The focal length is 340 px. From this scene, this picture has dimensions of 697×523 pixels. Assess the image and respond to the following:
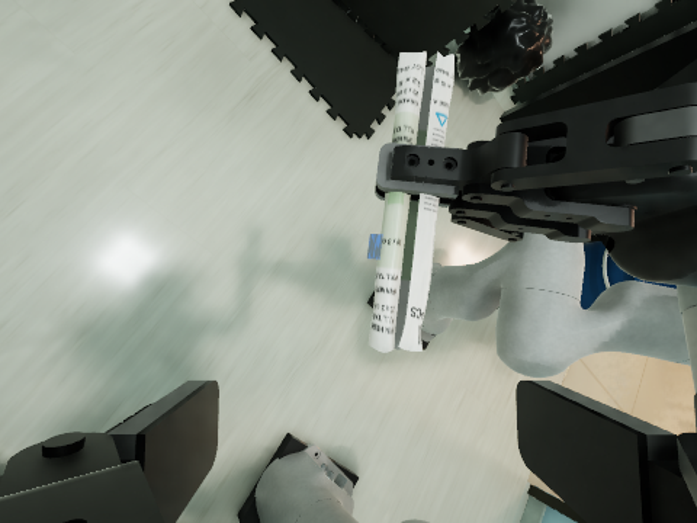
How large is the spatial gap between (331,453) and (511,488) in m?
0.674

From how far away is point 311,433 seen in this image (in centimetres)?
74.3

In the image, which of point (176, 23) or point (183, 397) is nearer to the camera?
point (183, 397)

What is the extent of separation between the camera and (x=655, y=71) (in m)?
0.829

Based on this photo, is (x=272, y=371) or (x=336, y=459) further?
(x=336, y=459)

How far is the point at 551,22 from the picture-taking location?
887mm

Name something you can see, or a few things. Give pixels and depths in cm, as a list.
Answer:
- foam mat [366, 87]: 84.3 cm
- white printed tube [407, 256]: 17.1 cm

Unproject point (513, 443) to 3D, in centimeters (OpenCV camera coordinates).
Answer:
(50.3, 56.5, 109.2)

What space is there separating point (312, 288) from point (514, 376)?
2.482 ft

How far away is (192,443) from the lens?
0.074m

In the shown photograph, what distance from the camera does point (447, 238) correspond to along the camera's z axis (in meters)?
0.981

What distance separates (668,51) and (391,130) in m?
0.610

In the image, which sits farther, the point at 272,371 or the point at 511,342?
the point at 272,371

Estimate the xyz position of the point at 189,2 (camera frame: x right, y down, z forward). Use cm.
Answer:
(-31.0, -50.0, 64.6)

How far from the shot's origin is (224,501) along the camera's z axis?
0.644 metres

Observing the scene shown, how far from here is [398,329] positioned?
0.166m

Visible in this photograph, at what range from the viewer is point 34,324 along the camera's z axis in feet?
1.665

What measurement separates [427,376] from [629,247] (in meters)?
0.812
